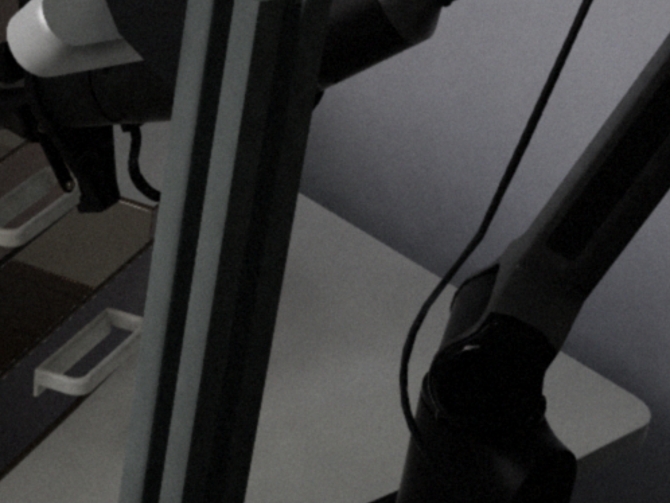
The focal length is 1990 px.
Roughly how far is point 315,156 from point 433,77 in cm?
16.4

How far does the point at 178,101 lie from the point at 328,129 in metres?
0.999

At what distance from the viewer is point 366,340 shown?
1.460 m

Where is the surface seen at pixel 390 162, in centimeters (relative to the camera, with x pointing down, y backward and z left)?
(-7.7, -171.6, -4.8)

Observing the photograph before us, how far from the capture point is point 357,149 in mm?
1740

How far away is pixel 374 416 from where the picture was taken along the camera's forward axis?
4.507 ft

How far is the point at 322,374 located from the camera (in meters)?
1.411

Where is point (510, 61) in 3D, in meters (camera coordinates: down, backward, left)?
(-0.153, -1.602, -0.141)

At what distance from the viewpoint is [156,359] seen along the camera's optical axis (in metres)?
0.807

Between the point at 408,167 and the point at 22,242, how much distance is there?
21.98 inches

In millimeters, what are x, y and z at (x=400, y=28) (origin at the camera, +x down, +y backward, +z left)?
(-115, -1028, -34)

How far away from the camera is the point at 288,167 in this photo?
0.768m

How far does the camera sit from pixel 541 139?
5.247 ft

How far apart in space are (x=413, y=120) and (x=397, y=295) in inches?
8.56

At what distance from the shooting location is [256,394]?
82.0 cm

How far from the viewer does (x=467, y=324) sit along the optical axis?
109.4 cm

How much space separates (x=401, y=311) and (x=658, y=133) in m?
0.500
